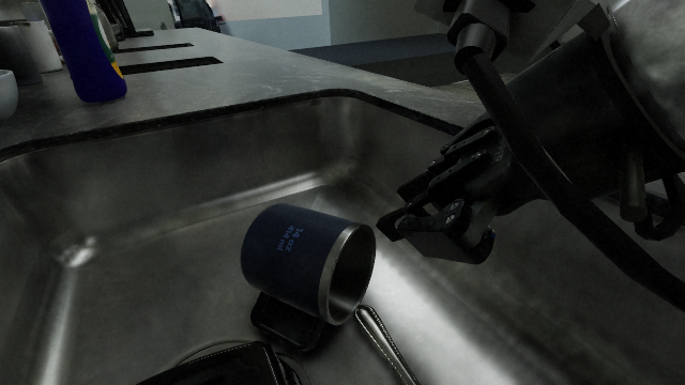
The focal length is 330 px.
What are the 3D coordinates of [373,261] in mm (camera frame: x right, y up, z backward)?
(30, -68, -326)

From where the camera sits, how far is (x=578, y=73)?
13.5 centimetres

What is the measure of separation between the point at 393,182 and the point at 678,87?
0.333 m

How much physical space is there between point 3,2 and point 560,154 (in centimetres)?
136.9

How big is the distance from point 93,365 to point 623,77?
396mm

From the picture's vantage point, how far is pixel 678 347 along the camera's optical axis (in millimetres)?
207

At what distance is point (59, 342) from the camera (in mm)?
288

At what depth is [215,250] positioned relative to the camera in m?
0.390

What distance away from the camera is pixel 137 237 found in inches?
16.41

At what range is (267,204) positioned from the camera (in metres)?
0.472

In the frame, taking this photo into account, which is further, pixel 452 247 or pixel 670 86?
pixel 452 247

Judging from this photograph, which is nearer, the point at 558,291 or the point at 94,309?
the point at 558,291

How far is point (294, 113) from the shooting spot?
468mm

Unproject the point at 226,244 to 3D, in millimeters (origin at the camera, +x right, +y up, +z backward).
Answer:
(-141, -63, -399)

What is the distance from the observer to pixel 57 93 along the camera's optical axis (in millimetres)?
521

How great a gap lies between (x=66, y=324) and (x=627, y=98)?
0.435m

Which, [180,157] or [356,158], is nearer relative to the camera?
[180,157]
